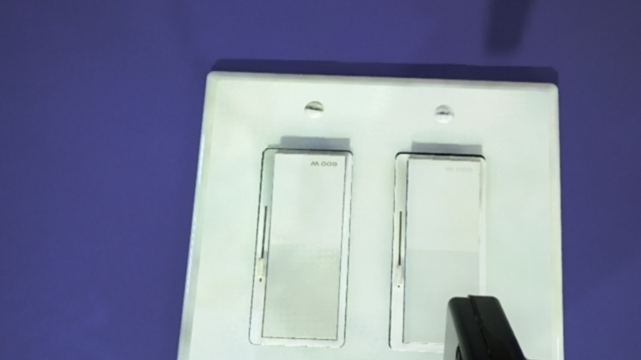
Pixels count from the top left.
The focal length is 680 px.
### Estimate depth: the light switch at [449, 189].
around 22.8 cm

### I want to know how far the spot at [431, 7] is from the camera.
around 25.7 cm

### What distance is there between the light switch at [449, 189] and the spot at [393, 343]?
around 5.5 cm

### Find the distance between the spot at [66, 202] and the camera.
around 24.2 cm

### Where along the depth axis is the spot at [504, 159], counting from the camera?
around 23.3 cm

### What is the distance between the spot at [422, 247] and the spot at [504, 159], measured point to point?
around 4.3 cm

